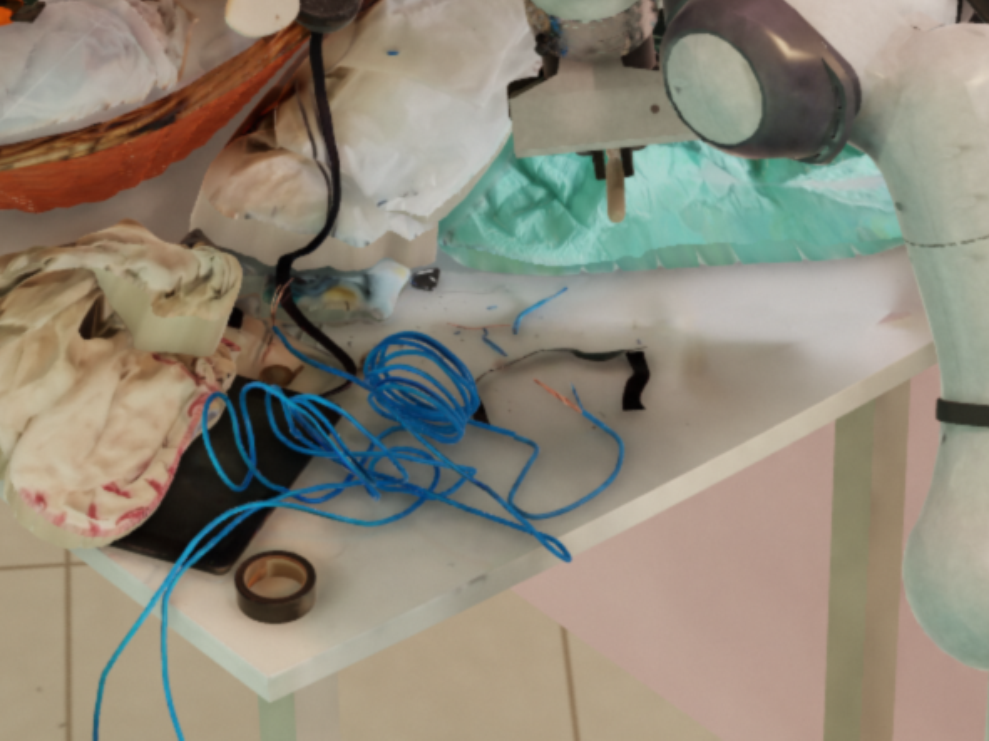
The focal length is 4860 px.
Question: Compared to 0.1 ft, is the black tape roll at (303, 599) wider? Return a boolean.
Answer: True

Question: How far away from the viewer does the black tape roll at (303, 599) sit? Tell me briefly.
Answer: About 10.6 ft.

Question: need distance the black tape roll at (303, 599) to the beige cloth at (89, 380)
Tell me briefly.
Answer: It comes to 0.8 ft.

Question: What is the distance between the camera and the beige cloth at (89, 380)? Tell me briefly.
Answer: Depth: 11.1 ft.

